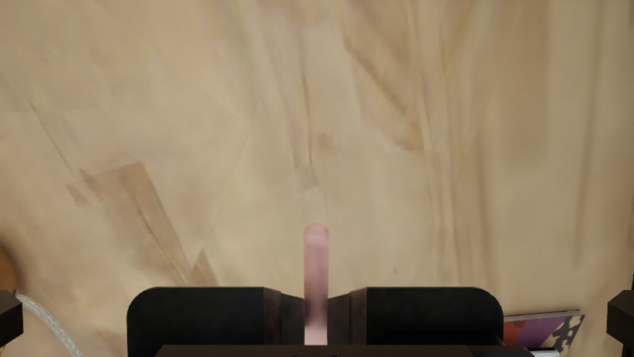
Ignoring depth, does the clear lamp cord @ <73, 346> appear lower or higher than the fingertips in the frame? lower
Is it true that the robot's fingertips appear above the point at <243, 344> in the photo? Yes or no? yes
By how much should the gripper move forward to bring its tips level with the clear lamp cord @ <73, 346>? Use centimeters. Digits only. 13.1
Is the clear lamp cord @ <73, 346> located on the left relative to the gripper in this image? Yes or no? yes
